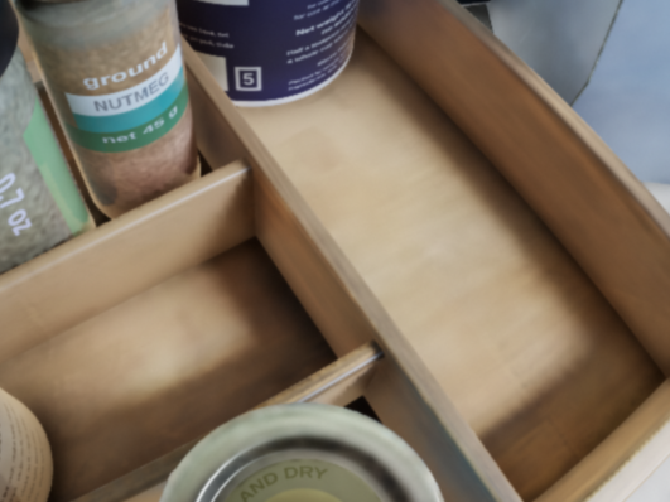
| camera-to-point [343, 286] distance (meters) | 0.152 |
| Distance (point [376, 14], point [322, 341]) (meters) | 0.139 |
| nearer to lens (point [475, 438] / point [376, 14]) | point [475, 438] |
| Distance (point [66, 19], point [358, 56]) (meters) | 0.151 |
